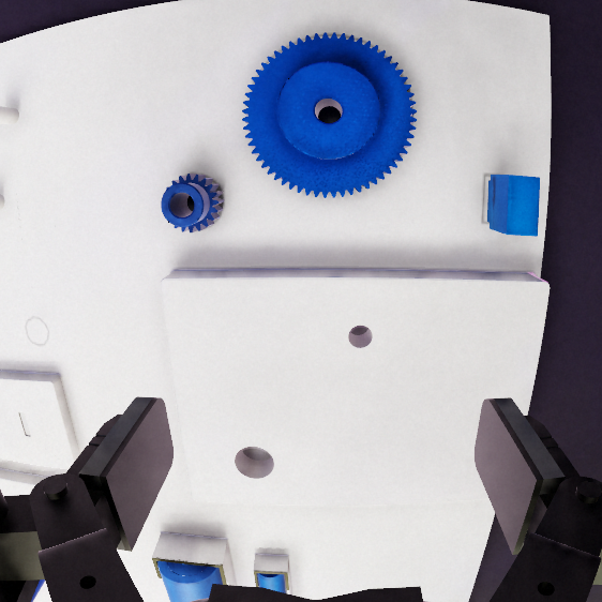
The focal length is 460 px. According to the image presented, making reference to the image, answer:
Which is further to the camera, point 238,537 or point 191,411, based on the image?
point 238,537

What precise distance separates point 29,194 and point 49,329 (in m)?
0.063

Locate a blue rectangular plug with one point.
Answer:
[517, 213]

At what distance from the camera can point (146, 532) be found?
22.3 cm

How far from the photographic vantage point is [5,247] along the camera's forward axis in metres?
0.183

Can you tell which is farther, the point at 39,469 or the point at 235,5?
the point at 39,469

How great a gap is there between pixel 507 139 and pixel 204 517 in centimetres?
22.7

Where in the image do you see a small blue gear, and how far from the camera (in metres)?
[171,198], 0.154 metres

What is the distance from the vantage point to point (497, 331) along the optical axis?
0.166m

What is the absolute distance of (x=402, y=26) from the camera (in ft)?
0.492

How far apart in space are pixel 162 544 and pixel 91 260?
0.491 feet

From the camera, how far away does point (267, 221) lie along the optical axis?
0.570 ft

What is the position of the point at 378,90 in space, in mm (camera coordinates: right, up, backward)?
(26, 75, -149)

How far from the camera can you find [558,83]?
0.156 metres

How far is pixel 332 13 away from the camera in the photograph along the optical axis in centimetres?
15.0

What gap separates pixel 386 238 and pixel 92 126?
129mm

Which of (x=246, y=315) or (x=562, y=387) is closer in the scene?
(x=246, y=315)

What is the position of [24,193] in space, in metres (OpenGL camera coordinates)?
(-0.124, 0.049, -0.175)

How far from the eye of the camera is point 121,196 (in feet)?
0.571
